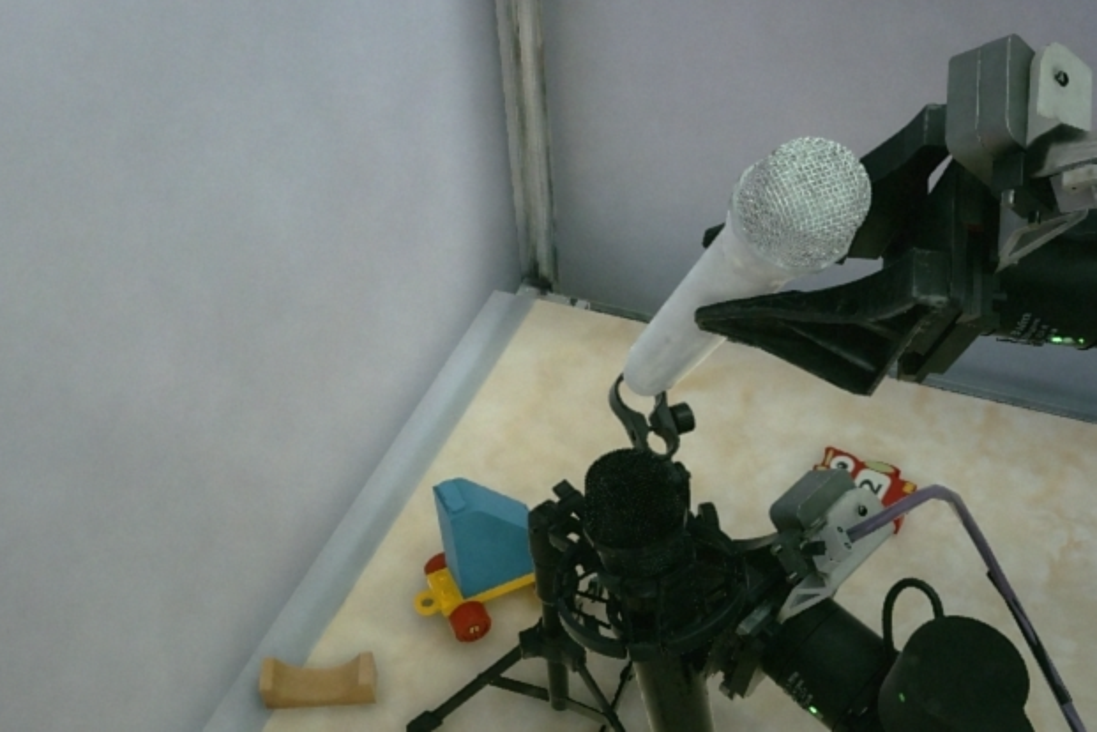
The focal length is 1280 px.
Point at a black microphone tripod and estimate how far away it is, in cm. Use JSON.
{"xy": [550, 559], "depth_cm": 72.0}
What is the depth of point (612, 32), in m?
1.010
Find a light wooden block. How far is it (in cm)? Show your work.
Location: (279, 678)
Endpoints: (260, 685), (377, 677)
Span in the image = sqrt((377 - 260)**2 + (685 - 677)**2) = 117 px
True span ~ 7.9 cm
Distance from the camera = focal length * true span / span in the image = 1280 * 7.9 / 117 = 86.4 cm
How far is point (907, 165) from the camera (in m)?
0.495
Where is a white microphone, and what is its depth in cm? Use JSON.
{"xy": [811, 191], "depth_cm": 47.2}
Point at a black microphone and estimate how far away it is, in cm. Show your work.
Location: (633, 501)
Endpoints: (635, 447), (635, 578)
Span in the image = 578 - 447 = 131 px
True span ~ 6.3 cm
Distance from the camera = focal length * true span / span in the image = 1280 * 6.3 / 131 = 61.6 cm
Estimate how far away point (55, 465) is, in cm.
66.8
